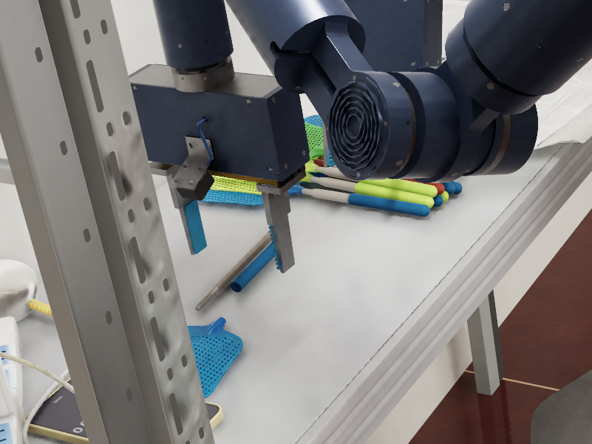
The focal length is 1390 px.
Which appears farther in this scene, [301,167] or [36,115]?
[301,167]

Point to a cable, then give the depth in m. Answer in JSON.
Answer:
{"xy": [27, 423], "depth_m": 1.153}

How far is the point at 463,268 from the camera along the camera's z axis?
1.289m

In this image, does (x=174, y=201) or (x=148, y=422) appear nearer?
(x=148, y=422)

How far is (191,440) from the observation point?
95.1cm

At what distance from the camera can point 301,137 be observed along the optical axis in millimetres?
1143

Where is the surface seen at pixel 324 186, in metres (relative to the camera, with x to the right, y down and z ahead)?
(0.030, -0.038, 1.490)

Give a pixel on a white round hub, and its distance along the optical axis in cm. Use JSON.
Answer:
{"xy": [9, 284], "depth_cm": 132.4}

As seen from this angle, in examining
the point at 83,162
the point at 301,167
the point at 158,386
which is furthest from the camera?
the point at 301,167

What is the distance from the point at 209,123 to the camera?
1148 mm

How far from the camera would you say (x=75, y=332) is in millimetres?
863

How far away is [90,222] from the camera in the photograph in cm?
85.7

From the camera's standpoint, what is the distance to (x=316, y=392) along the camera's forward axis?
1148mm

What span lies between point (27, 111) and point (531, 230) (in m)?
0.732

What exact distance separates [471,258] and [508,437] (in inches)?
39.37

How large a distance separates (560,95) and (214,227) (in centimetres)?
43.2

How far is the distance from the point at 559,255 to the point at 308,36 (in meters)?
1.828

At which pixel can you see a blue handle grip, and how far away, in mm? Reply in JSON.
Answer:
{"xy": [267, 256], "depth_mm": 1349}

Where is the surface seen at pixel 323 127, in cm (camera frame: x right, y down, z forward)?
(2.7, -9.3, 137.3)

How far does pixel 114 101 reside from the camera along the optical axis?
0.841 m
